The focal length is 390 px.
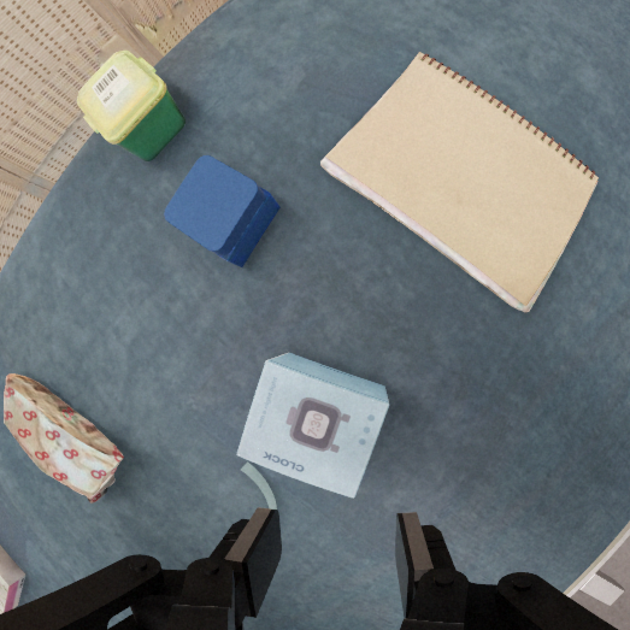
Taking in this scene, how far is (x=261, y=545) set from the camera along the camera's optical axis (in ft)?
0.34

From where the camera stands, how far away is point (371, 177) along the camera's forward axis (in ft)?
0.98

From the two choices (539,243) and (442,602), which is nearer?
(442,602)

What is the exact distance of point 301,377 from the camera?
0.788 ft

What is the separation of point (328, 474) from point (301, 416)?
4.2 centimetres

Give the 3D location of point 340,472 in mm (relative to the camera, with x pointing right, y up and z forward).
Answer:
(14, -102, 235)

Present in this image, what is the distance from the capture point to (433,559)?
93mm

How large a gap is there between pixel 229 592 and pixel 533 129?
37.6 cm

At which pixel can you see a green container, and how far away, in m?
[149, 125], 0.293 m

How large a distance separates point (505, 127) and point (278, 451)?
31.9 cm

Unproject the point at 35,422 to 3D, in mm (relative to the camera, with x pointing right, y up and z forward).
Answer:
(-271, -109, 300)

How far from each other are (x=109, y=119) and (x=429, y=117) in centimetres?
27.8

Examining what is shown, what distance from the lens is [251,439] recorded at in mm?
244

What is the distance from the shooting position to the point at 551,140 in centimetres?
27.4

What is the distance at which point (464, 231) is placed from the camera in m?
0.29

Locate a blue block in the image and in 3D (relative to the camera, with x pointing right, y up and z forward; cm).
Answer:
(207, 204), at (-8.0, 7.8, 26.7)

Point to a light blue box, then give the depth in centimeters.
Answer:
(306, 425), 23.9 centimeters

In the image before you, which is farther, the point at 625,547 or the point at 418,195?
the point at 625,547

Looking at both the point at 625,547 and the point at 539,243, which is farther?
the point at 625,547

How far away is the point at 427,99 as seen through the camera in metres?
0.29

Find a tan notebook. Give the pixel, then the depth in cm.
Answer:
(489, 171), 28.5 cm
